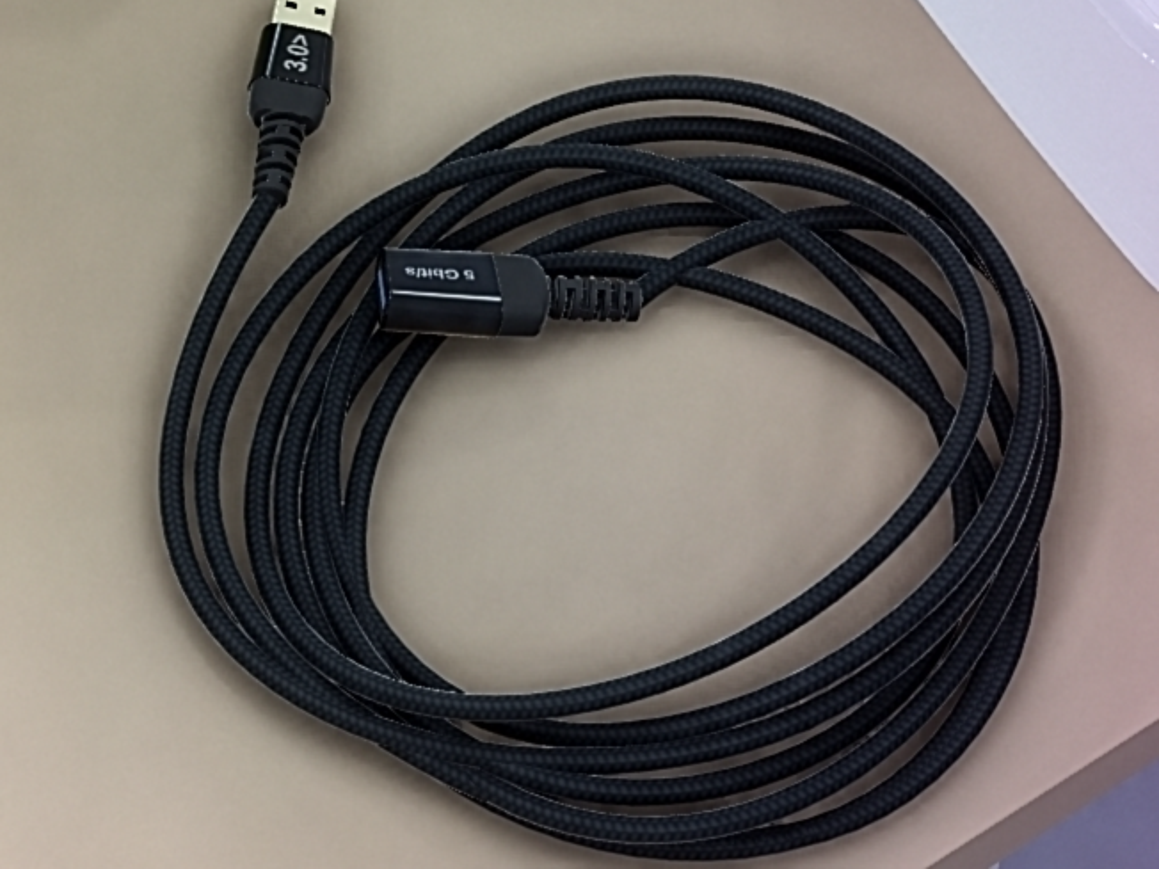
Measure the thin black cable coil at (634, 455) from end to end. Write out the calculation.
True size ≈ 16.2 cm
Edge pixels: (183, 343), (1039, 557)
Size in pixels = √((1039 - 183)² + (557 - 343)²) = 882 px
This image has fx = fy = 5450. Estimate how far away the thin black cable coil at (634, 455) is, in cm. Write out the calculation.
Distance from the camera = focal length × true size / size in pixels = 5450 × 16.2 / 882 = 100.1 cm
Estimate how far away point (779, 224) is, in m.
1.02
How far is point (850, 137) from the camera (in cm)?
101.8
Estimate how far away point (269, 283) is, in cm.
102.3
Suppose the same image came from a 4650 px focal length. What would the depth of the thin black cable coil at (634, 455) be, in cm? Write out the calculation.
Distance from the camera = focal length × true size / size in pixels = 4650 × 16.2 / 882 = 85.4 cm
